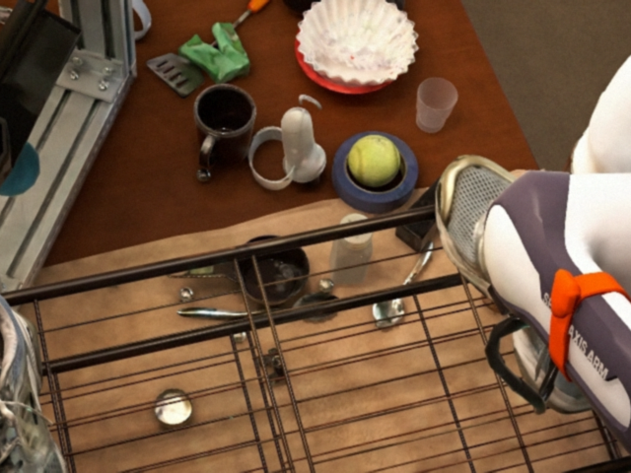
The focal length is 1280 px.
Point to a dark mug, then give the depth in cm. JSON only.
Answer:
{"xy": [222, 136], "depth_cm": 154.6}

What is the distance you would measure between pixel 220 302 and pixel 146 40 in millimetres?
399

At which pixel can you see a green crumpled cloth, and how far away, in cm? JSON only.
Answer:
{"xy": [220, 72], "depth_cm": 166.8}

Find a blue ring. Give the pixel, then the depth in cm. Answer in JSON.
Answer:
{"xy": [401, 195], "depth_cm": 159.3}

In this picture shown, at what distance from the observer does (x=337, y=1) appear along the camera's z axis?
1.690 metres

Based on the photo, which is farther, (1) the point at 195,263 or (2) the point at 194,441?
(2) the point at 194,441

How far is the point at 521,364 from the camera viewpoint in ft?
3.834

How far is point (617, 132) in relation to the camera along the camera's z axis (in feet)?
2.807

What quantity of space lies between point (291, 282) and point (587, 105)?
51.86 inches

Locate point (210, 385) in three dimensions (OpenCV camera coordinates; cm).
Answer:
(-12.2, 17.3, 148.1)

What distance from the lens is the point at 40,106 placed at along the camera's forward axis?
132.4 cm

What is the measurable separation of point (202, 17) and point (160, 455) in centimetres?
62.1

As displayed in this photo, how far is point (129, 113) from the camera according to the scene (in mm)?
1650

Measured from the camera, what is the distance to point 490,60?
8.881 feet

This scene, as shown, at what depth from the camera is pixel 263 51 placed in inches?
67.52

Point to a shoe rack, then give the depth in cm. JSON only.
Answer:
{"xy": [114, 278], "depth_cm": 118.4}

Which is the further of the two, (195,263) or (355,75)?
(355,75)

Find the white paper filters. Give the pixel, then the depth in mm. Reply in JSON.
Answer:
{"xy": [342, 38], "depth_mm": 1712}

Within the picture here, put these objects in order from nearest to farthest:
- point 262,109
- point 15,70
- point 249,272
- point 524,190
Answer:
point 524,190
point 15,70
point 249,272
point 262,109

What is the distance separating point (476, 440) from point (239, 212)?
0.406 metres

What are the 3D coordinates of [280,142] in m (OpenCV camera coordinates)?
(-0.045, -0.122, 1.649)

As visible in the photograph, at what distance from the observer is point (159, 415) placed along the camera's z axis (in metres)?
1.454
